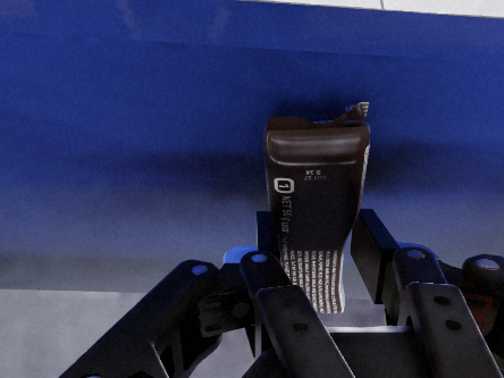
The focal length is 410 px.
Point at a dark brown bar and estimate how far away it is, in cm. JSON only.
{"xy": [316, 226], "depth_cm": 15.4}
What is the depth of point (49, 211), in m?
0.228
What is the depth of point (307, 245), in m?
0.164
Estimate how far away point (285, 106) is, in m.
0.141
